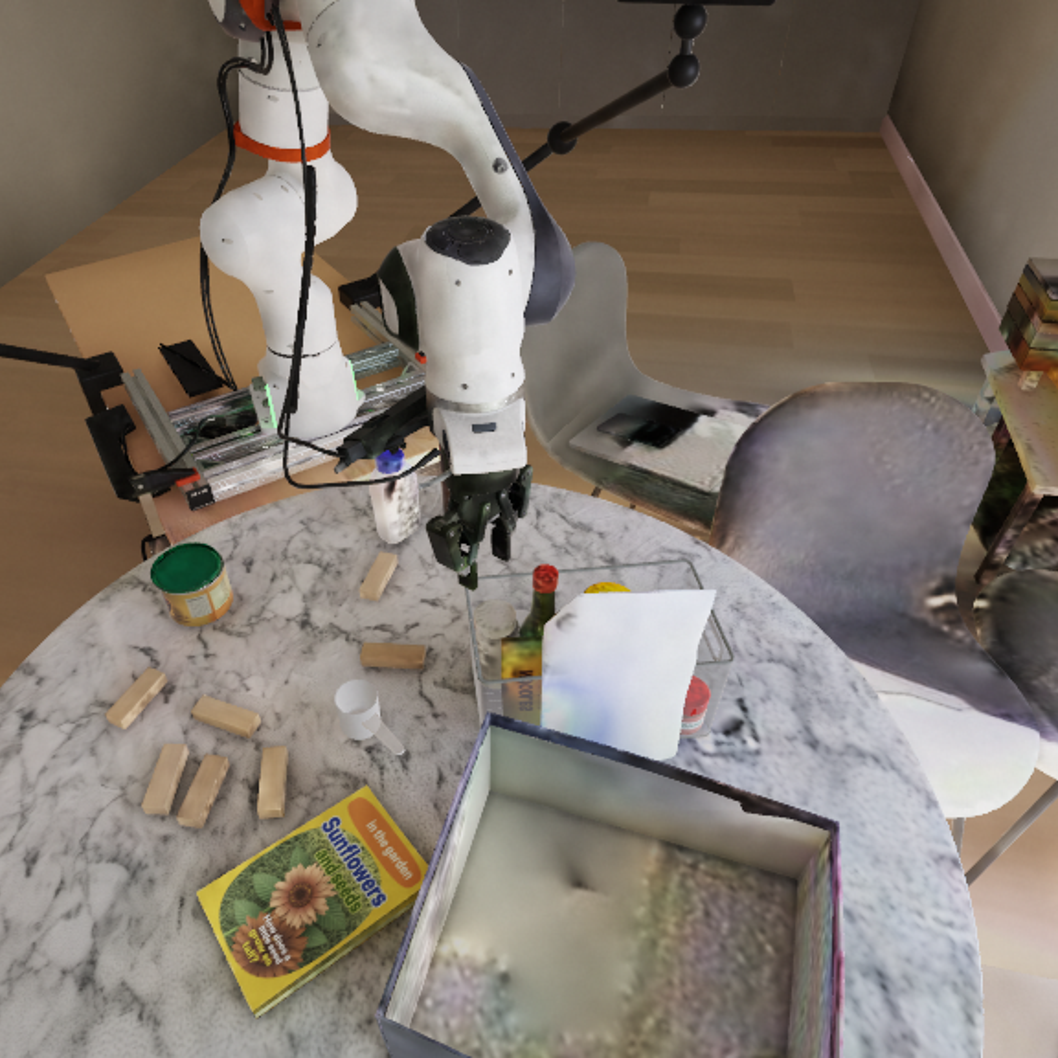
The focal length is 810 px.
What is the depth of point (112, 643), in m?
1.019
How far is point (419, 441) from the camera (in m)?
1.354
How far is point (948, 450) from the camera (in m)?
1.255
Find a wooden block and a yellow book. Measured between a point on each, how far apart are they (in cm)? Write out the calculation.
Wooden block: at (208, 768), depth ≈ 85.7 cm
Yellow book: at (320, 919), depth ≈ 73.3 cm
Offset in the image plane ≈ 16.6 cm
Depth offset = 85.7 − 73.3 = 12.4 cm
Straight-line distance = √(offset in the image plane² + depth offset²) = √(16.6² + 12.4²) = 20.7 cm
